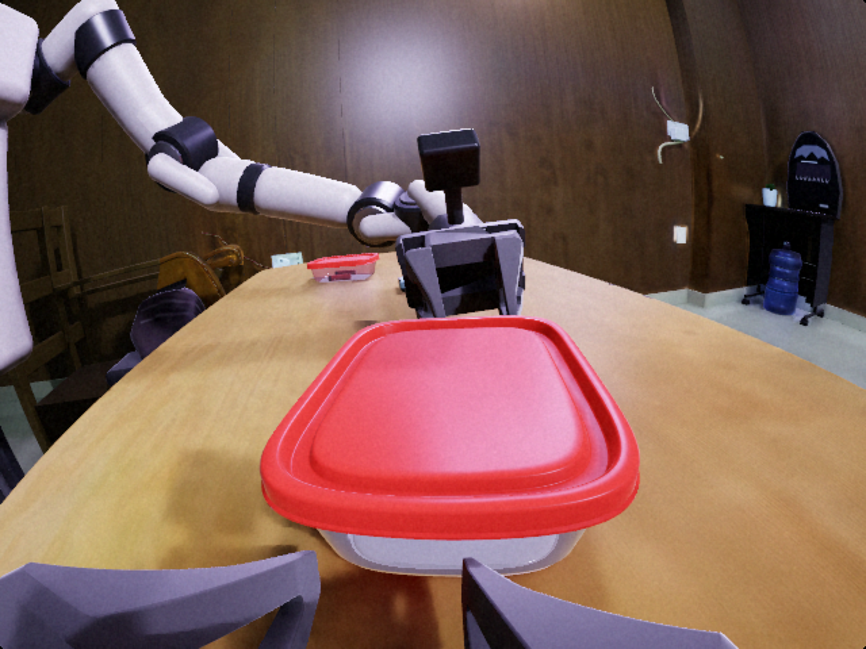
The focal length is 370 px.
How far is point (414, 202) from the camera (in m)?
0.349
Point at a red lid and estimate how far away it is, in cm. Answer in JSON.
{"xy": [495, 429], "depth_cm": 11.3}
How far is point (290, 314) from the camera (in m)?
0.459
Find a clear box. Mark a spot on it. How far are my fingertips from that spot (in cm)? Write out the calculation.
Where the fingertips would meet: pixel (389, 575), depth ≈ 8.4 cm
Clear box: pixel (360, 269), depth ≈ 62.9 cm
Ahead = object depth − fingertip depth = 62.9 − 8.4 = 54.5 cm
Right of the fingertips ≈ -11.3 cm
Down from the fingertips ≈ -16.3 cm
Straight-line distance = √(ahead² + right² + down²) = √(54.5² + (-11.3)² + (-16.3)²) = 58.0 cm
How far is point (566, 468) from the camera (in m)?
0.092
